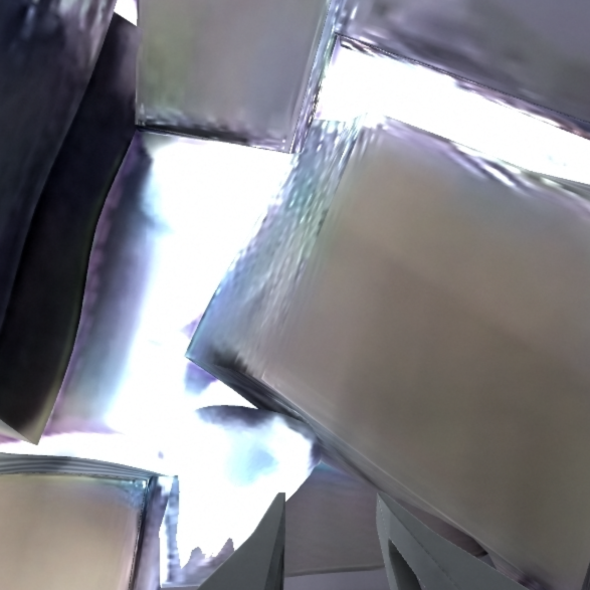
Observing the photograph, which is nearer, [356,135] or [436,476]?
[436,476]

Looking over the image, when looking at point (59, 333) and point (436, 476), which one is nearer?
point (436, 476)

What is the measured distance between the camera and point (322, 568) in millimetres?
155

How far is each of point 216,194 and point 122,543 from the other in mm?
199

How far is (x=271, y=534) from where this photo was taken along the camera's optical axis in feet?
0.278

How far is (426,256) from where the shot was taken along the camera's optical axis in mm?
167

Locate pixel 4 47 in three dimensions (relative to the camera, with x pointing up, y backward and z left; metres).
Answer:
(0.100, -0.119, 0.117)

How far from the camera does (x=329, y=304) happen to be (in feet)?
0.543

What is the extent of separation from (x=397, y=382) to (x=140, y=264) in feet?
0.548

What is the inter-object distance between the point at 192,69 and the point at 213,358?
184 mm

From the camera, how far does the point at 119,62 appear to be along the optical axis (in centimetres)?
18.8

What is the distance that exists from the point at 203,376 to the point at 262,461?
0.188 ft

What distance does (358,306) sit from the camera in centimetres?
16.5

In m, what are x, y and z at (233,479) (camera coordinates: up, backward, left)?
(-0.098, -0.160, 0.033)

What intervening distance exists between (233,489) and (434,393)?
0.119 meters

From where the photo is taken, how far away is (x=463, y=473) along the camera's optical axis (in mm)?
157

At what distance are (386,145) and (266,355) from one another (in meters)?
0.140

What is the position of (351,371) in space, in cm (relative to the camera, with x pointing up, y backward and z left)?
(-4.1, -16.2, -3.1)

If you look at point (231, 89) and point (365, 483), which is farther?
point (231, 89)

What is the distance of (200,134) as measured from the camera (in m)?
0.185

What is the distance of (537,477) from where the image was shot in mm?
156
